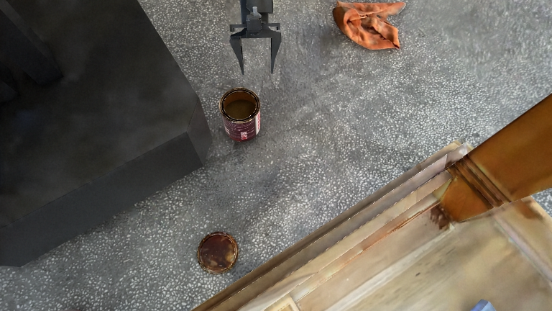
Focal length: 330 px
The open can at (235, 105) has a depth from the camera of 94 cm.
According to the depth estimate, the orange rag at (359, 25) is 112 cm from the camera.
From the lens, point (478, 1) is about 120 cm away.
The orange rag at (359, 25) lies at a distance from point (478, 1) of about 47 cm.
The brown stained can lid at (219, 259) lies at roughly 84 cm from the camera.
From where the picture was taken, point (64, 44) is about 76 cm away.
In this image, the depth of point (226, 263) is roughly 83 cm.
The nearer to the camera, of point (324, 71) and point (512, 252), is point (512, 252).
